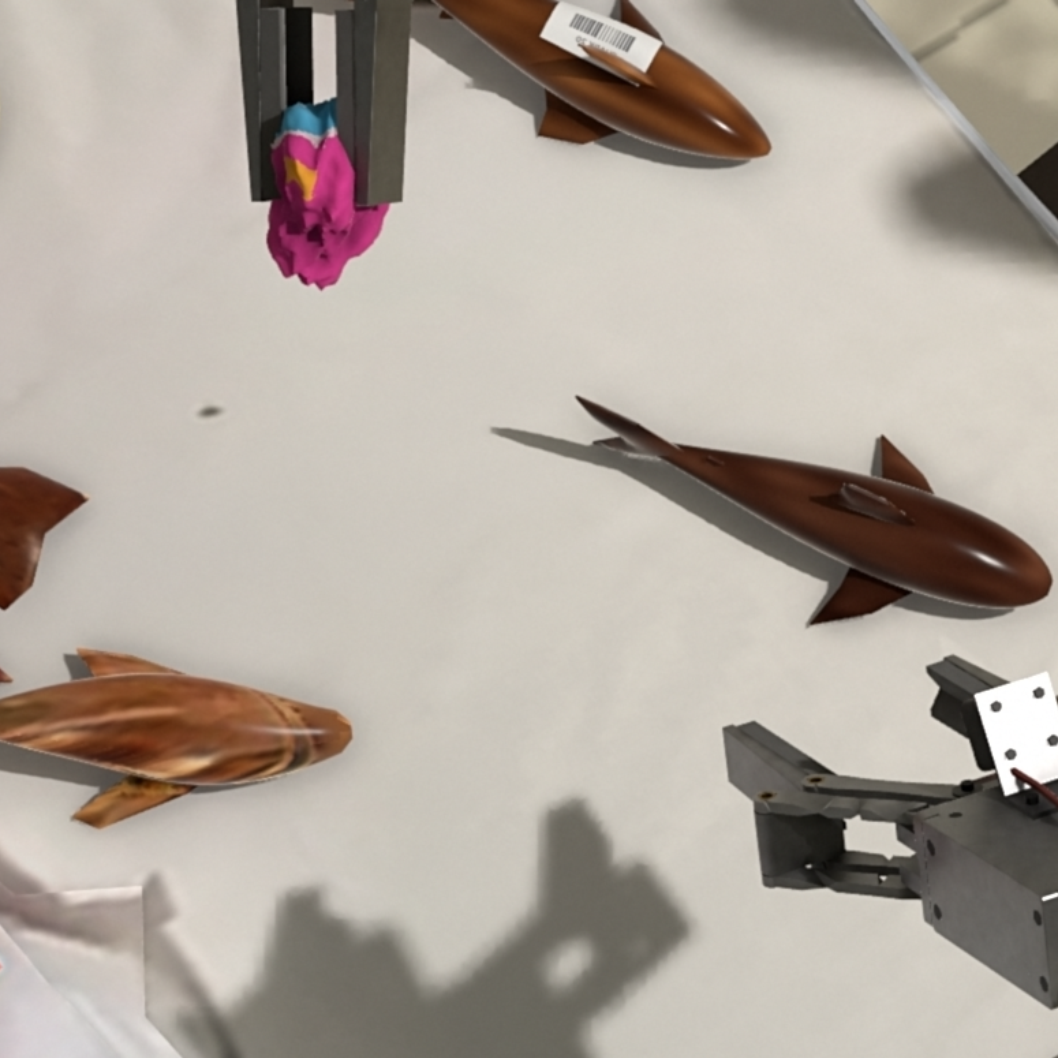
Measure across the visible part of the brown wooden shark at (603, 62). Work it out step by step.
True size: about 4.9 cm
Endpoints: (596, 140), (608, 17)
Size in pixels = sqrt((608 - 596)^2 + (140 - 17)^2) = 124 px
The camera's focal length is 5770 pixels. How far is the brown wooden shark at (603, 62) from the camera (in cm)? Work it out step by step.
Depth = focal length * true size / size in pixels = 5770 * 4.9 / 124 = 228.0 cm
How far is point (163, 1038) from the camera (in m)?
2.146
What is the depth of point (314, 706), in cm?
216.3
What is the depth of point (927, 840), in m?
1.843
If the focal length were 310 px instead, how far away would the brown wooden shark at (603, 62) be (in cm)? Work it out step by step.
Depth = focal length * true size / size in pixels = 310 * 4.9 / 124 = 12.2 cm
